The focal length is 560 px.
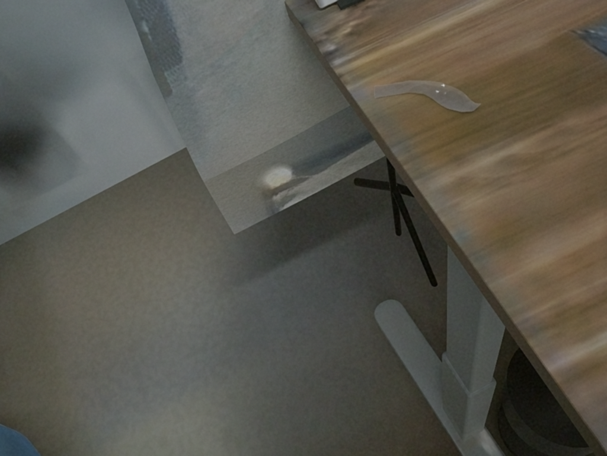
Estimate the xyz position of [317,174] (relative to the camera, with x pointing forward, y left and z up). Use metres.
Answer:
(0.909, -0.023, 0.086)

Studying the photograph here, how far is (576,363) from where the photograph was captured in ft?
1.24

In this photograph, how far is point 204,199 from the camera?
164.2cm

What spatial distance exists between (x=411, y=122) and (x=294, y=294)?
95.5 cm

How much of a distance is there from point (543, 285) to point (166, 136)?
145.5 cm

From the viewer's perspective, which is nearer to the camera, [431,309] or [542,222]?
[542,222]

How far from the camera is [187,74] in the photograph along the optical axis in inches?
25.31

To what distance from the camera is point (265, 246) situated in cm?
151.4

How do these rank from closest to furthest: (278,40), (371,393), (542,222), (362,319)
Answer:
(542,222), (278,40), (371,393), (362,319)

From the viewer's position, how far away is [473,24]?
0.56 metres

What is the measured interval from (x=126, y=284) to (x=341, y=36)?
1151 millimetres

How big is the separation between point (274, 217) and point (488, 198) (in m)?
1.12

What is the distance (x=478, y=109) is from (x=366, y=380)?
0.89 m

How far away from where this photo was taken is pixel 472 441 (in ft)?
3.71

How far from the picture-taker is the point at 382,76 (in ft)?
1.81

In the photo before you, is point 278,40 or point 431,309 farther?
point 431,309

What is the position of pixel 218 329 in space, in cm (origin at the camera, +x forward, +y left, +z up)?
(141.7, 21.6, -25.8)

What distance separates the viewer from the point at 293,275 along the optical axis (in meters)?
1.45

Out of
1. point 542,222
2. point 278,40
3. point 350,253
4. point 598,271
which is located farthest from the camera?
point 350,253

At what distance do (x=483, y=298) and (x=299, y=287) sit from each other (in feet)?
2.97

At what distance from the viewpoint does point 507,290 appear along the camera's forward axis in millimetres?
414

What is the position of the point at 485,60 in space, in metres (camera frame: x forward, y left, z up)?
(0.533, -0.173, 0.160)

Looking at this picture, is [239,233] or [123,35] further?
[239,233]
